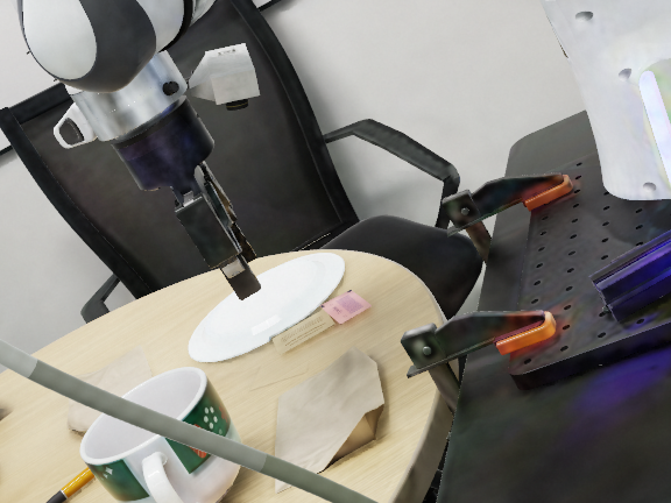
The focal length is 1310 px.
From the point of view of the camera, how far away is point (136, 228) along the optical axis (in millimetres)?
2084

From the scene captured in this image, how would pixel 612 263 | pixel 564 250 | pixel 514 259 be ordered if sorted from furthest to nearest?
pixel 514 259 → pixel 564 250 → pixel 612 263

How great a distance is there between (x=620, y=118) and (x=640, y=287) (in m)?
0.107

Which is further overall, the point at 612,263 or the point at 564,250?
the point at 564,250

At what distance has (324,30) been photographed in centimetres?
221.6

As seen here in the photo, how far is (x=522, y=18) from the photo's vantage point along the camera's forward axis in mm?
2197

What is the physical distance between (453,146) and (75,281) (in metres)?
0.743

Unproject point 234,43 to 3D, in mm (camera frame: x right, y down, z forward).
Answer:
(-163, -336, 2108)

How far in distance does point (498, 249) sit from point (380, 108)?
1.255 m

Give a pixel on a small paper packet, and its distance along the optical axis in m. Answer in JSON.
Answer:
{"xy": [324, 324], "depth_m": 1.252}

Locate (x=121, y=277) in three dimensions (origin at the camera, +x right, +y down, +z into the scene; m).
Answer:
(-0.338, 0.041, 2.061)

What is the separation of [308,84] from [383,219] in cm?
30.5

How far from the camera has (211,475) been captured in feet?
3.382

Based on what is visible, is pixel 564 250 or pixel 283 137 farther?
pixel 283 137

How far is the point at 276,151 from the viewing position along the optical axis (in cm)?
214.1

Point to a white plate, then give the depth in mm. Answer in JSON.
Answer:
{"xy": [298, 293], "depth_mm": 1319}

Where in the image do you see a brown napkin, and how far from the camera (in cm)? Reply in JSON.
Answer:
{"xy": [332, 403], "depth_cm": 110.5}

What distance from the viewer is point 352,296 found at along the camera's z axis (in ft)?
4.186

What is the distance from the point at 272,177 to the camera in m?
2.153

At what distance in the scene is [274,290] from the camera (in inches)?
53.80

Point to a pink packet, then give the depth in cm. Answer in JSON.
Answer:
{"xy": [347, 303], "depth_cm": 126.3}
